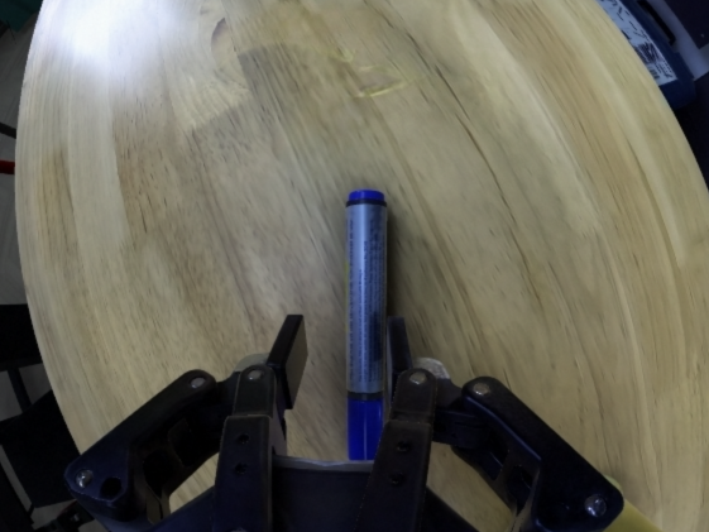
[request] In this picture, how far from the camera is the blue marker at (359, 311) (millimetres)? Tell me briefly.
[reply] Close to 142 mm.
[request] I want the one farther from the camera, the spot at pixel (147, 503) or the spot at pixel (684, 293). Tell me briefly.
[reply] The spot at pixel (684, 293) is the more distant one.
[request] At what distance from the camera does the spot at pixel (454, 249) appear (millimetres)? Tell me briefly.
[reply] 158 mm from the camera.
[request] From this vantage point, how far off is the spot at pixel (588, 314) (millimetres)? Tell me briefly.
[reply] The camera is 150 mm from the spot at pixel (588, 314).
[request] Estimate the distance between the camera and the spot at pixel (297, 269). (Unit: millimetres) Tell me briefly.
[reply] About 164 mm from the camera.
